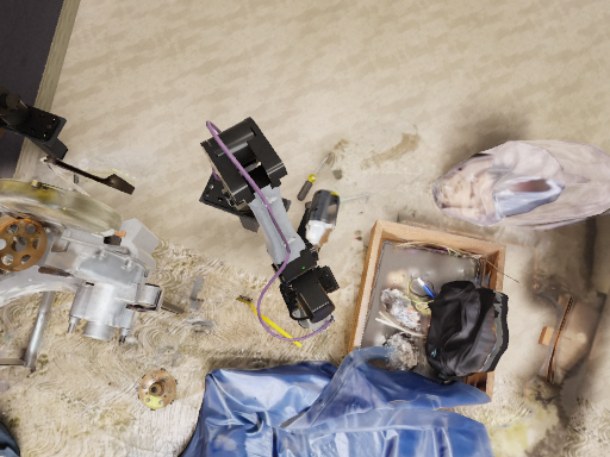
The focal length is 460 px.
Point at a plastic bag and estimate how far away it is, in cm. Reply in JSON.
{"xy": [546, 185], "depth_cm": 115.6}
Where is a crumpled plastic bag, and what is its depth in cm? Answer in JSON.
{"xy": [400, 310], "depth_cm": 116.7}
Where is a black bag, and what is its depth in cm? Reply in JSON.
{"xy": [459, 305], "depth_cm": 112.5}
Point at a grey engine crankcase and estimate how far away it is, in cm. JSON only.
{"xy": [100, 255], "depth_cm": 93.0}
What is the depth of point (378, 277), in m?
1.239
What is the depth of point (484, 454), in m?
1.153
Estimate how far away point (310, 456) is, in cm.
114.2
